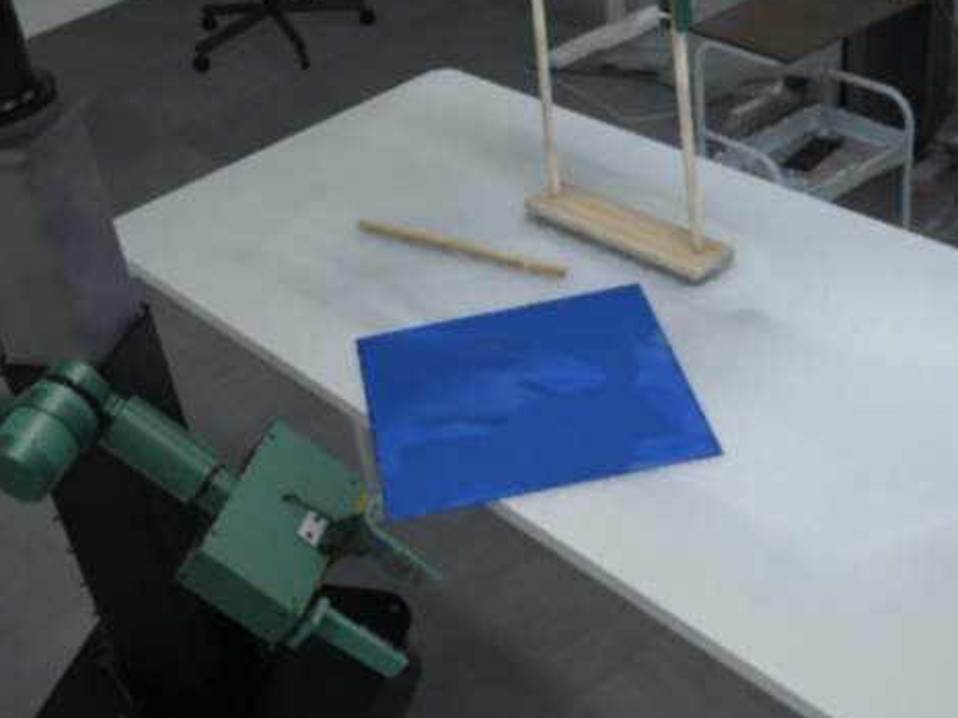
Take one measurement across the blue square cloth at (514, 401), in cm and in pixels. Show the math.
Actual span ≈ 39.9 cm
Opposite edges: (372, 430), (682, 368)
Span in the image = sqrt((682 - 372)^2 + (430 - 368)^2) = 316 px
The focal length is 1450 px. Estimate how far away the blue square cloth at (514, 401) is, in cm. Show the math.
Distance = focal length * actual span / span in the image = 1450 * 39.9 / 316 = 183.1 cm
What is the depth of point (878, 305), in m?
1.882
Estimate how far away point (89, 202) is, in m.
1.569
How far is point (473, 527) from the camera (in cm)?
279.8
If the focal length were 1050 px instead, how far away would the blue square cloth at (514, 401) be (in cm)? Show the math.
Distance = focal length * actual span / span in the image = 1050 * 39.9 / 316 = 132.6 cm
